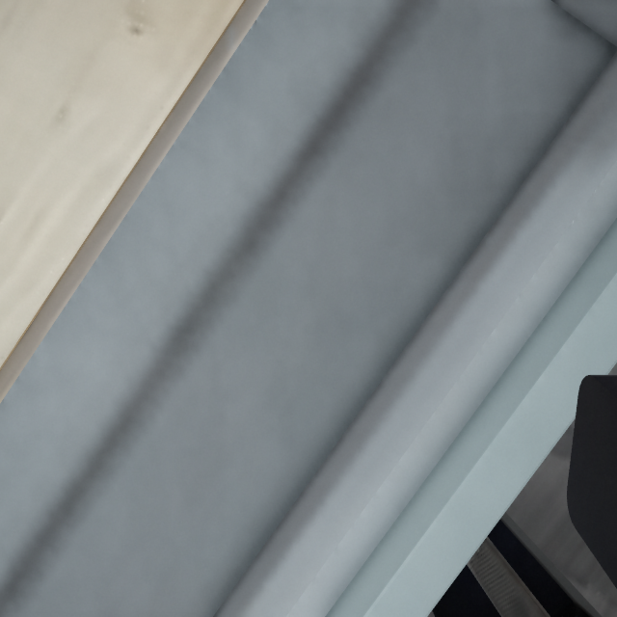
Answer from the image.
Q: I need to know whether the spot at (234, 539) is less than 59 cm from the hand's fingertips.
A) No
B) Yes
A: B)
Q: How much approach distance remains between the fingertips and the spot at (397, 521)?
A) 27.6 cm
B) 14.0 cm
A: B)
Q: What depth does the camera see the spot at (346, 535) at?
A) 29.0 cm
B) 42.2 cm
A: A)
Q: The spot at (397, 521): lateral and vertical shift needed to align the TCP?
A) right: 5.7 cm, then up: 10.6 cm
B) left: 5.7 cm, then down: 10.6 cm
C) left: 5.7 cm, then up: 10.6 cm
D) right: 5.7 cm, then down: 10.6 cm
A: D)
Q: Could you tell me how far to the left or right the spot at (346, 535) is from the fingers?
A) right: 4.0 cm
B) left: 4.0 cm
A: A)
